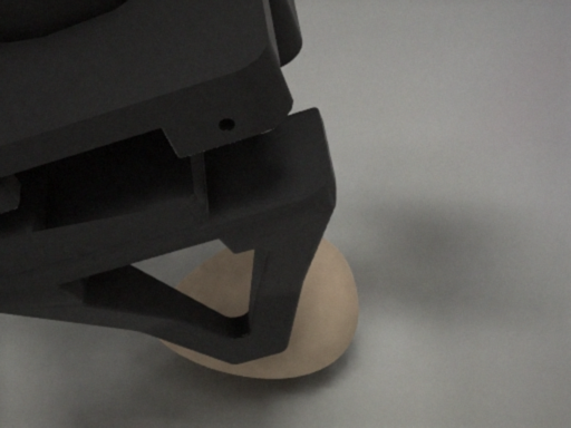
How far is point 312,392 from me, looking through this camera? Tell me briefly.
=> Depth: 261 millimeters.
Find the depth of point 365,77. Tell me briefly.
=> That's 351 millimeters.
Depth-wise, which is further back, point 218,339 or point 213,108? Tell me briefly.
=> Looks like point 218,339.
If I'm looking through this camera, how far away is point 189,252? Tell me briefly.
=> 295 millimeters from the camera.
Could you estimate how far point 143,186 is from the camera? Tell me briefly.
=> Looks like 157 millimeters.
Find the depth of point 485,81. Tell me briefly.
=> Estimated at 350 millimeters.
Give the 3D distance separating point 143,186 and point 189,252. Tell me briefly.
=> That's roughly 138 millimeters.
